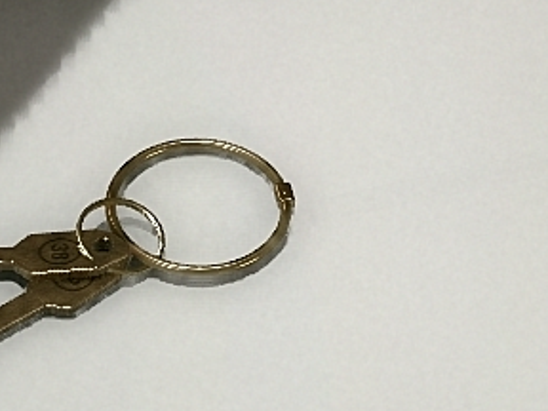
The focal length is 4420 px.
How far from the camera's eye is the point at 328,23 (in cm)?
97.6

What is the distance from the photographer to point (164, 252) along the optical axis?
36.64 inches

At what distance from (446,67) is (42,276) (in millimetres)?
108

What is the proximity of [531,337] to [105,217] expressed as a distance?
9.5cm

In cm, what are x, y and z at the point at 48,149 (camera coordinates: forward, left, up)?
(94.9, 4.8, 1.2)

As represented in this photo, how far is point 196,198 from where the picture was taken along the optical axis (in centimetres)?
94.1

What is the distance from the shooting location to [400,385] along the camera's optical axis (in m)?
0.906

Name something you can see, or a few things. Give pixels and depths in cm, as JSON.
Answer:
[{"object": "keys", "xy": [63, 261], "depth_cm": 92.1}]

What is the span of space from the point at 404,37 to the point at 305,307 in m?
0.082

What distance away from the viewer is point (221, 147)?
947mm

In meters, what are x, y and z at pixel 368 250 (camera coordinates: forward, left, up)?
(0.932, -0.020, -0.009)

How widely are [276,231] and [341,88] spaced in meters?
0.047

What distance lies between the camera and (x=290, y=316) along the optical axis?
91.9cm

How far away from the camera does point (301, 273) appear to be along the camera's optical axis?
3.041 ft

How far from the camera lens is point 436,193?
94.3 centimetres
